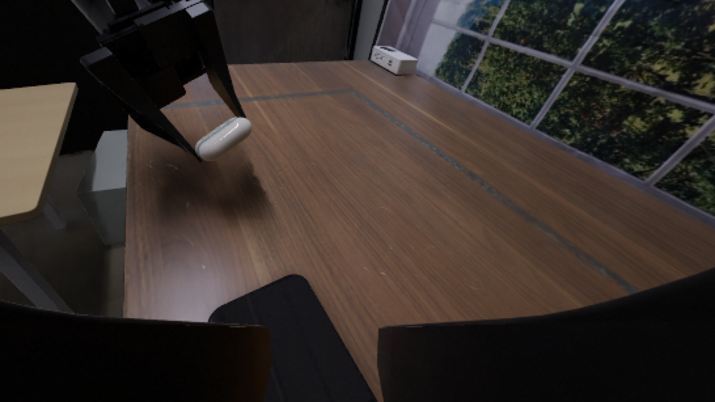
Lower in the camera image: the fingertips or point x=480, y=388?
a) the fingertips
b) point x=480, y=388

b

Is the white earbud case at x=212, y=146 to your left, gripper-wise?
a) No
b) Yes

b

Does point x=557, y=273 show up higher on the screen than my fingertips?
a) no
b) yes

b

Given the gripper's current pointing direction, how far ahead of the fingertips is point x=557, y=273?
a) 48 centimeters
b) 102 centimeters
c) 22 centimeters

c

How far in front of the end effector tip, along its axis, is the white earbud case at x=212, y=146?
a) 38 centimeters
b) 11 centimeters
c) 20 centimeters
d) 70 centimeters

c

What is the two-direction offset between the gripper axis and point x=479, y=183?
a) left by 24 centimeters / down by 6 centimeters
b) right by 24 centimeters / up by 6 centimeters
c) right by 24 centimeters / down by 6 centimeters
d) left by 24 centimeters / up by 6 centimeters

c

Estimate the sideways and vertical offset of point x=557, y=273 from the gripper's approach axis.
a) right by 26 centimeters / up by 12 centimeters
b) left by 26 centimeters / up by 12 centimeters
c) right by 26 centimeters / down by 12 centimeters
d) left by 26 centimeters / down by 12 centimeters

c

